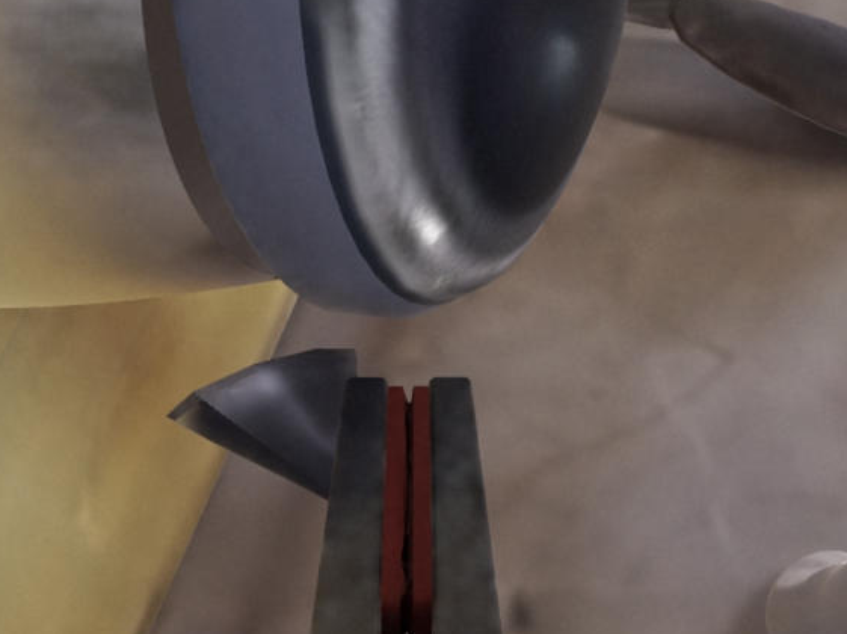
- Please check if the fingers are aligned to the surface at (511, 62) within 1 inch. Yes or no?
- no
- Find: distance between gripper tips and the surface at (529, 23). Round it.
- 2 inches
